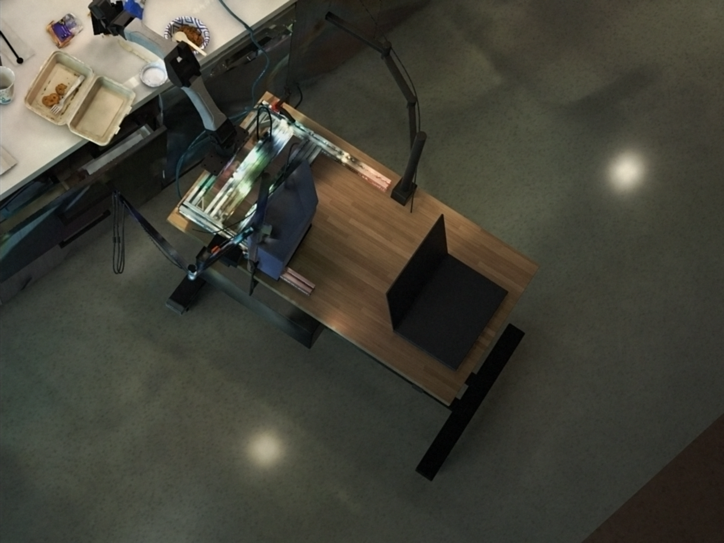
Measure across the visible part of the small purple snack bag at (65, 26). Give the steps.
Physical size ≈ 11.6 cm
Edge pixels: (51, 38), (77, 18)
Apparent size = √((77 − 51)² + (38 − 18)²) = 33 px
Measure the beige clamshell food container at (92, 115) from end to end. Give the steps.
Physical size ≈ 31.6 cm
Edge pixels: (36, 74), (121, 122)
Apparent size = √((121 − 36)² + (122 − 74)²) = 98 px
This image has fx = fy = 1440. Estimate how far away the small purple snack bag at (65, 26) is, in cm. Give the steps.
Distance = focal length × physical size ÷ apparent size = 1440 × 11.6 ÷ 33 = 506.2 cm
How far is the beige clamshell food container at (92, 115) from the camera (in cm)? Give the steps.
Distance = focal length × physical size ÷ apparent size = 1440 × 31.6 ÷ 98 = 464.3 cm
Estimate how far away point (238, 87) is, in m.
5.307
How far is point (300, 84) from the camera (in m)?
5.796
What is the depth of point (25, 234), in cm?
488.7
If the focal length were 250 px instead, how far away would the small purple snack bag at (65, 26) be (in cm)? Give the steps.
Distance = focal length × physical size ÷ apparent size = 250 × 11.6 ÷ 33 = 87.9 cm
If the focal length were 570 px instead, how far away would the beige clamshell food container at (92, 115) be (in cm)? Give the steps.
Distance = focal length × physical size ÷ apparent size = 570 × 31.6 ÷ 98 = 183.8 cm
